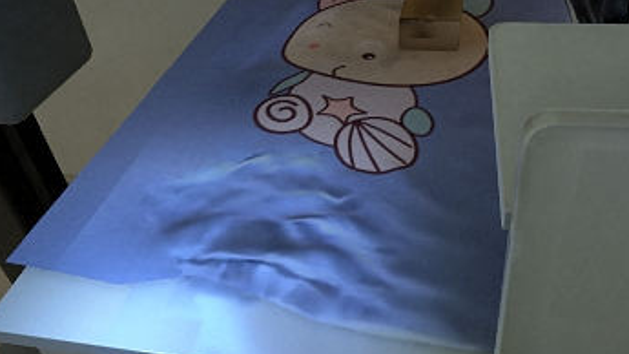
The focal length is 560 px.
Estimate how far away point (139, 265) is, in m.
0.395
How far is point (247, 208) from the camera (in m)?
0.428
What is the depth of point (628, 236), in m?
0.226
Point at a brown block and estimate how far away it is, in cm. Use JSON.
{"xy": [433, 20], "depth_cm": 56.9}
